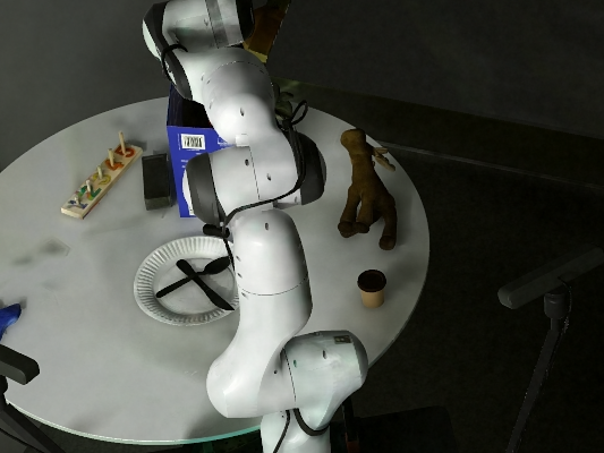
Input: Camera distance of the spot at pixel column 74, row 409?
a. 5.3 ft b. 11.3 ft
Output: b
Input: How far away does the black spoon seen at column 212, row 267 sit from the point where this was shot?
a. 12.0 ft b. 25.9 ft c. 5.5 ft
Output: a
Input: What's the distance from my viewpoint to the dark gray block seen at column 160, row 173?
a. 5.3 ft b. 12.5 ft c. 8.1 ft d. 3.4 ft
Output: b
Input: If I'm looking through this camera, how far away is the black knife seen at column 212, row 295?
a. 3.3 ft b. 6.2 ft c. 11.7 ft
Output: c
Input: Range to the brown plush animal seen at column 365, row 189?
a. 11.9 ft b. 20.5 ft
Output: a
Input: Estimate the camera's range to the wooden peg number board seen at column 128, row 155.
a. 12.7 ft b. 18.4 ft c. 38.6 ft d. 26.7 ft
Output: a
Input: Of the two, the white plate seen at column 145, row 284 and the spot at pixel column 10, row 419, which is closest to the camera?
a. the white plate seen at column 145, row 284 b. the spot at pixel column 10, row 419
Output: b
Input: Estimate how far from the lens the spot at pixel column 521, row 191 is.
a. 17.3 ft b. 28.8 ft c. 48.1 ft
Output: a
